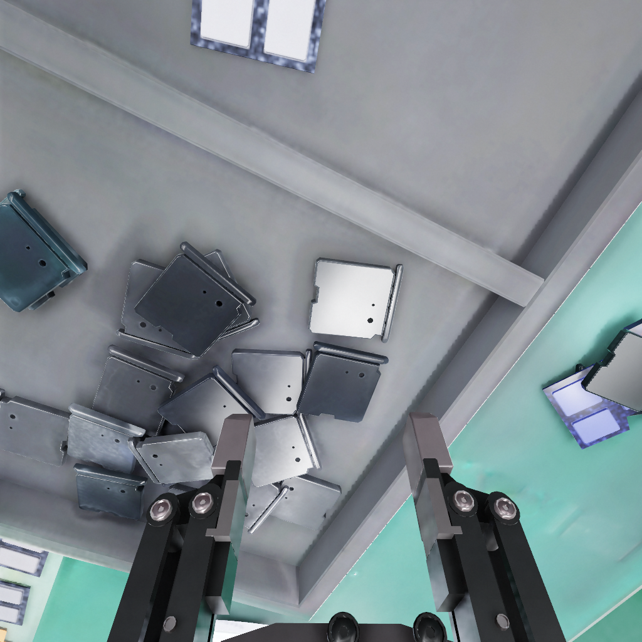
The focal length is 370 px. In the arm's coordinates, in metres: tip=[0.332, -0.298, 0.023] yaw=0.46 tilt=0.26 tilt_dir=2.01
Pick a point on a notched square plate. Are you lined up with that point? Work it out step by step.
Notched square plate: at (344, 313)
Spot straight below the gripper: (325, 333)
Offset right in the picture ≈ 0.009 m
Offset up in the picture ≈ 0.013 m
Picture right, in the arm's axes = (cos(yaw), sin(yaw)) = (cos(0.46), sin(0.46)) = (0.896, 0.444)
Picture up, in the arm's axes = (-sin(yaw), cos(yaw)) = (-0.444, 0.896)
Move = offset right × picture right + offset up × picture up = 0.009 × (0.896, 0.444) + 0.013 × (-0.444, 0.896) = (0.002, 0.016) m
New position = tip + move = (0.332, -0.298) + (0.002, 0.016) = (0.334, -0.282) m
Distance to move = √(0.002² + 0.016²) = 0.016 m
Lined up (within 0.02 m)? 0.016 < 0.02, so yes
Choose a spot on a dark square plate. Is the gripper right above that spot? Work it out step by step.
Dark square plate: at (14, 266)
Spot straight below the gripper: (325, 333)
Offset right in the picture ≈ -0.139 m
Offset up in the picture ≈ 0.038 m
Picture right, in the arm's axes = (cos(yaw), sin(yaw)) = (cos(0.46), sin(0.46)) = (0.896, 0.444)
Picture up, in the arm's axes = (-sin(yaw), cos(yaw)) = (-0.444, 0.896)
Move = offset right × picture right + offset up × picture up = -0.139 × (0.896, 0.444) + 0.038 × (-0.444, 0.896) = (-0.141, -0.028) m
New position = tip + move = (0.332, -0.298) + (-0.141, -0.028) = (0.191, -0.326) m
Distance to move = √((-0.141)² + (-0.028)²) = 0.144 m
Lined up (within 0.02 m)? 0.144 ≥ 0.02, so no
